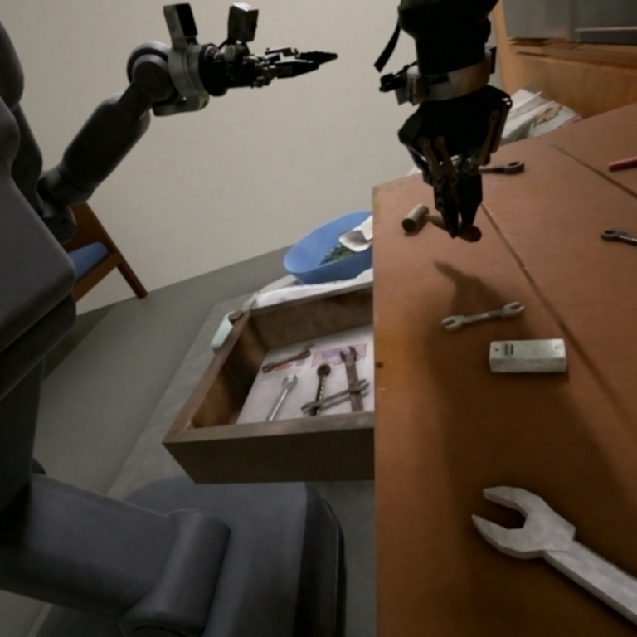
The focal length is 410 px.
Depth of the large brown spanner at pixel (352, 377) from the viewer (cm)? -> 54.3 cm
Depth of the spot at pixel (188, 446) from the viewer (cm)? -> 46.9 cm
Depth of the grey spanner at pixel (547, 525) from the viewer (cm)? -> 20.3 cm
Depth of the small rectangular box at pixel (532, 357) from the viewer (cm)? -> 28.7 cm
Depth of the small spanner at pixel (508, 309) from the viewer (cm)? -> 35.2 cm
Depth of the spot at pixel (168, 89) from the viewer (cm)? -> 66.1 cm
